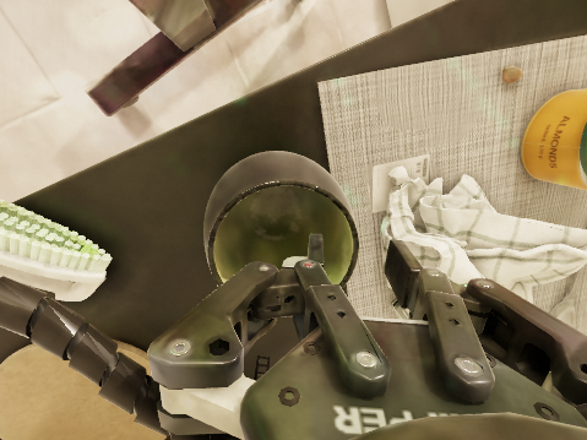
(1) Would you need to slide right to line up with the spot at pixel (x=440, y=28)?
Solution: yes
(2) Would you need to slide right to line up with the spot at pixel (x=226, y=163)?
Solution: no
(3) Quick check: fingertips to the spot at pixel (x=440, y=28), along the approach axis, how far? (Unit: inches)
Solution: About 5.0 inches, forward only.
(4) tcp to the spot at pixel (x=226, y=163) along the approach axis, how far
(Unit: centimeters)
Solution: That'd be 9.8 centimeters.
